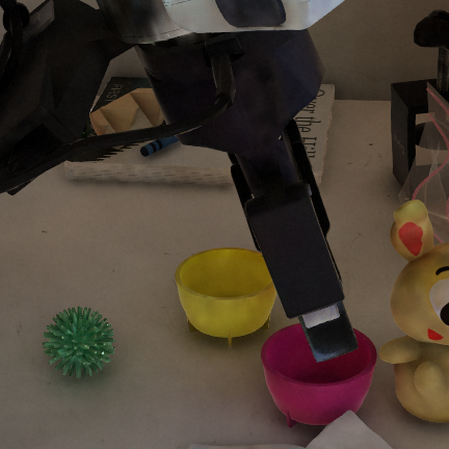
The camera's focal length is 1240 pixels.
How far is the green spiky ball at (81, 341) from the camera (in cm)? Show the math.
True span ~ 3.7 cm
Endpoints: (45, 348), (114, 335)
Apparent span = sqrt((114 - 45)**2 + (348 - 335)**2) = 70 px
Depth = focal length * true span / apparent span = 1240 * 3.7 / 70 = 65.5 cm
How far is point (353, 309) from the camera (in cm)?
74.0
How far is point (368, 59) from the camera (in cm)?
100.5
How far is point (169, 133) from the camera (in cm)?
45.2
